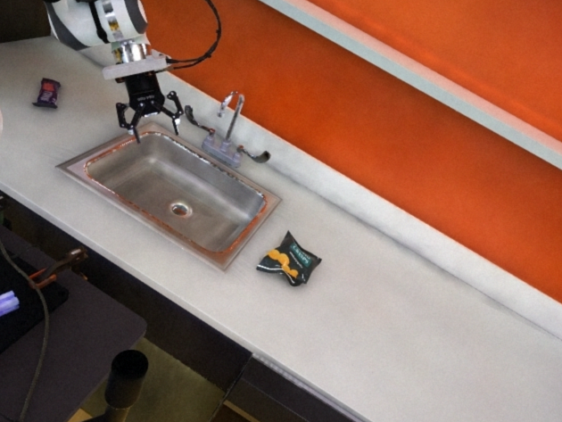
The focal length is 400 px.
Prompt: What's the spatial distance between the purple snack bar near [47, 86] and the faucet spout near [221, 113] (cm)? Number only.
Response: 52.4

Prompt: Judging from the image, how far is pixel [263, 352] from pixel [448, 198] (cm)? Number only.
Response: 70.2

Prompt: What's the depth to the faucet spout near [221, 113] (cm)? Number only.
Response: 107.7

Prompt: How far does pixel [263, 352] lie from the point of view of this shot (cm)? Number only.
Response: 82.1

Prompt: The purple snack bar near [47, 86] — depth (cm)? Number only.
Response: 115.1

